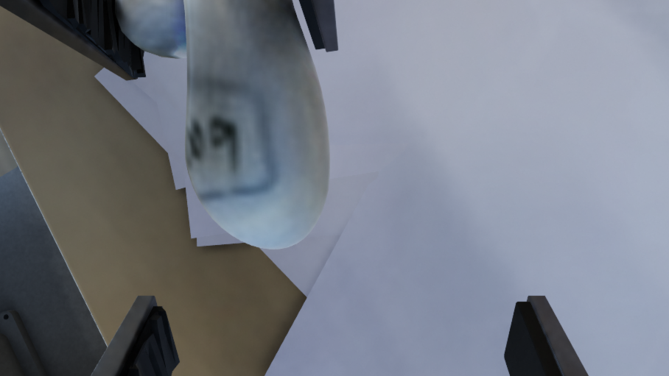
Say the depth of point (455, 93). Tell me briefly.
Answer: Looks like 11 inches.
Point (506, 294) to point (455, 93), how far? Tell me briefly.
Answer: Just about 5 inches.
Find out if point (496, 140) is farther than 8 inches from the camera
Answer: Yes.
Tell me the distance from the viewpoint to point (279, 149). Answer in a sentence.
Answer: The depth is 5 inches.
